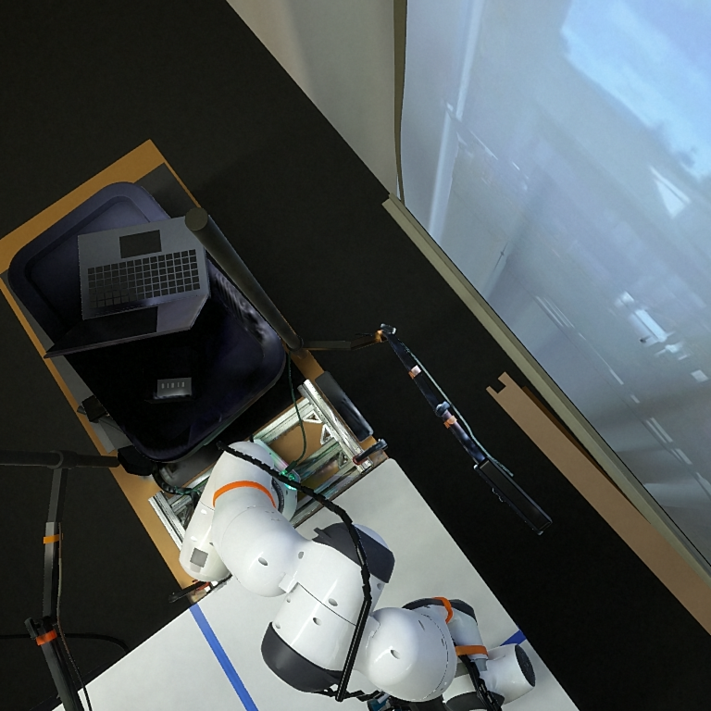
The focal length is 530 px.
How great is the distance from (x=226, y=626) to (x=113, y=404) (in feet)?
1.987

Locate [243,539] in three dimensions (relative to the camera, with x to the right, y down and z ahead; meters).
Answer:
(-0.155, 0.253, 0.730)

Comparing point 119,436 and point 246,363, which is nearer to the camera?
point 246,363

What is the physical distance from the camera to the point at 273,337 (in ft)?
4.012

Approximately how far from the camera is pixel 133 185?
1335 mm

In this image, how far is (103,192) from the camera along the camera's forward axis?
4.369 ft

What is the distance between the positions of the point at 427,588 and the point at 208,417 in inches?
26.10

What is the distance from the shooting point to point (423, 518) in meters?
1.317

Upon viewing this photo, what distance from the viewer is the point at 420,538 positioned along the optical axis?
4.289ft

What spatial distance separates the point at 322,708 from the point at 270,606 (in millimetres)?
254

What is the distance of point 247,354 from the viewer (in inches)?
48.67

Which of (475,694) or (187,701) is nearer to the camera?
(475,694)

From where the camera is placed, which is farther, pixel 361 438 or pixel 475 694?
pixel 361 438

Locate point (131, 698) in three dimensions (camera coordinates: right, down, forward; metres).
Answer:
(-0.536, 0.822, 1.270)

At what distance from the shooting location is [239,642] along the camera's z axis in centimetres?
128.2

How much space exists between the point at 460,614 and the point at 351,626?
1.209ft

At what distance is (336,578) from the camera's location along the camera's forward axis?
2.237 ft
